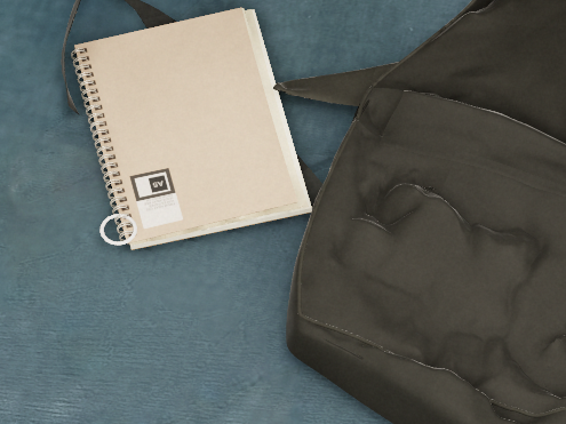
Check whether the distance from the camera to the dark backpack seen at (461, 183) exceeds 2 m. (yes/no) yes
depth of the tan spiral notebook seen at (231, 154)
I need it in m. 2.38
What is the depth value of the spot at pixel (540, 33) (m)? 2.40
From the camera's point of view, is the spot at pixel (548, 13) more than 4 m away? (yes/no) no
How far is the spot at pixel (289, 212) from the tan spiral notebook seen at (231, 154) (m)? 0.07
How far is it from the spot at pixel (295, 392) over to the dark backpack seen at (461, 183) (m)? 0.23
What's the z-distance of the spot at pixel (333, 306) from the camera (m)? 2.28
